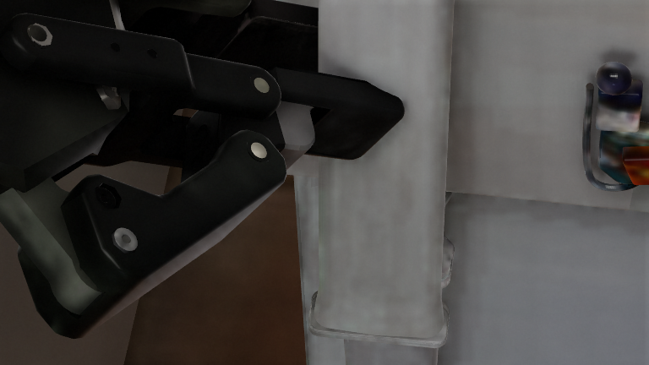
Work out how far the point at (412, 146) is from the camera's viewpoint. About 22.1 in.
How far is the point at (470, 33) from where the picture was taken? About 23.1 in.
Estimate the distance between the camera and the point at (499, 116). About 24.4 in.
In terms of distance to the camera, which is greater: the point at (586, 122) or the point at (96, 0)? The point at (586, 122).
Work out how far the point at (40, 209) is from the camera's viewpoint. About 18.6 in.
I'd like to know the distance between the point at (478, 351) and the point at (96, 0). About 12.9 in.
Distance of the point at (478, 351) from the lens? About 31.6 in.
